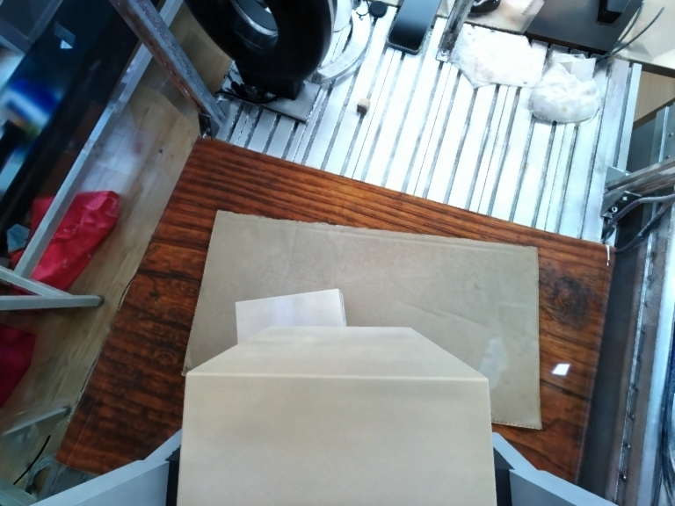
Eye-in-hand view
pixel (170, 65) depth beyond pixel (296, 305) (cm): 22.9
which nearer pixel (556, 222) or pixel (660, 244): pixel (660, 244)
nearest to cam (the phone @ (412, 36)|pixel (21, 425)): phone @ (412, 36)
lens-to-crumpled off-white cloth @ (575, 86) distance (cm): 47.2
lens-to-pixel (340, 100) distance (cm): 50.6
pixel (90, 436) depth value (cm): 41.4
